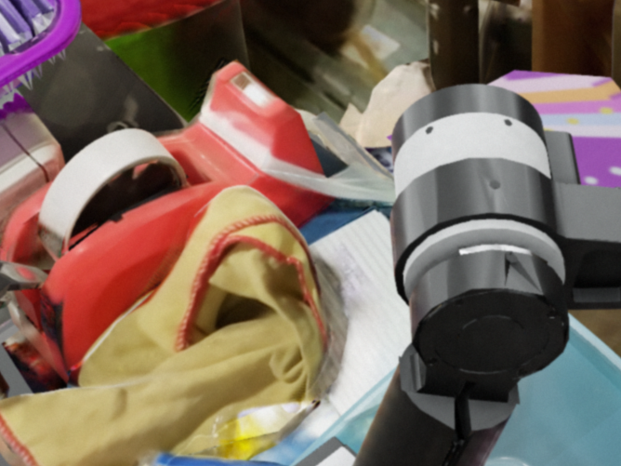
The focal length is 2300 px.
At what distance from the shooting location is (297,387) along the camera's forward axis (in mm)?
1326

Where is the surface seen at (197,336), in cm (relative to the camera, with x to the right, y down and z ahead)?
(-6.5, 5.9, 132.4)

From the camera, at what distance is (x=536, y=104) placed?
1.653 m

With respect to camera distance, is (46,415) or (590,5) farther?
(590,5)

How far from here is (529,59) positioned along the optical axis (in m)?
2.862

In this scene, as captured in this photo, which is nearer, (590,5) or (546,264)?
(546,264)

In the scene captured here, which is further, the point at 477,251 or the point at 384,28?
the point at 384,28

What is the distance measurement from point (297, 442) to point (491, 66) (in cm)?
158.0

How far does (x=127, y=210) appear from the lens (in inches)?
52.18

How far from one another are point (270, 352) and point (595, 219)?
0.484 meters

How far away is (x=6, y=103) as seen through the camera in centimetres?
137.8

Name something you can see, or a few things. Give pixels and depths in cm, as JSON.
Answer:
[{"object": "beige cloth", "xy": [241, 372], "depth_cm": 130.5}]

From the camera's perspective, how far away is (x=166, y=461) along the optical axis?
4.303 feet

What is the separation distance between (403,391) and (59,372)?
1.765 feet

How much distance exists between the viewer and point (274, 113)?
135.5 cm

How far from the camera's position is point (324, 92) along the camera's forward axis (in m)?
2.688

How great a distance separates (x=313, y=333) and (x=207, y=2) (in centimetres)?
101.5

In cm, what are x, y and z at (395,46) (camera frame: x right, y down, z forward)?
(10.1, -22.1, 272.4)
